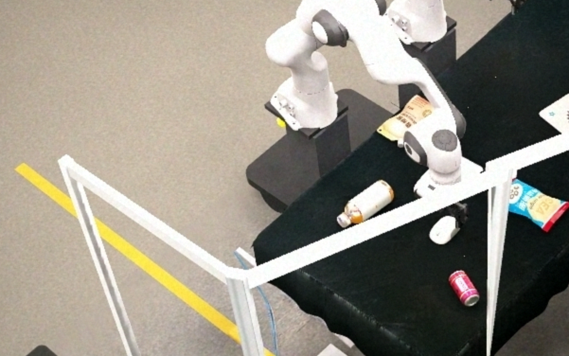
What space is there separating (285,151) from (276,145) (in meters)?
0.044

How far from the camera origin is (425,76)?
139.66 inches

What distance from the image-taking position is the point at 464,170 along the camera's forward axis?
12.802 feet

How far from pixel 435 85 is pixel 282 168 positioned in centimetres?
127.9

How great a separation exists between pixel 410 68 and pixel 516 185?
0.555 metres

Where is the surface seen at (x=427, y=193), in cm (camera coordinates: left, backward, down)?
(-38.5, -356.9, 4.2)

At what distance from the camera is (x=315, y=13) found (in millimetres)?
3628

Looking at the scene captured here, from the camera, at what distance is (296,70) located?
390.2 centimetres

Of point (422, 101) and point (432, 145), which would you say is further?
point (422, 101)

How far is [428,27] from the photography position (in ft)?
13.913

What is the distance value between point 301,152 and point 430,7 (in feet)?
2.013

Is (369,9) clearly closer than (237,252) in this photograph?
Yes

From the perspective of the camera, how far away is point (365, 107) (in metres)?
4.907

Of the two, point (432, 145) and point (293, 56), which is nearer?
point (432, 145)

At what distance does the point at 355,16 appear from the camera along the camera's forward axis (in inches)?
138.43

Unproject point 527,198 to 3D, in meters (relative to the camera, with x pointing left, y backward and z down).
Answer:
(-0.695, -3.790, 0.058)

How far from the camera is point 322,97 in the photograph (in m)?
4.012
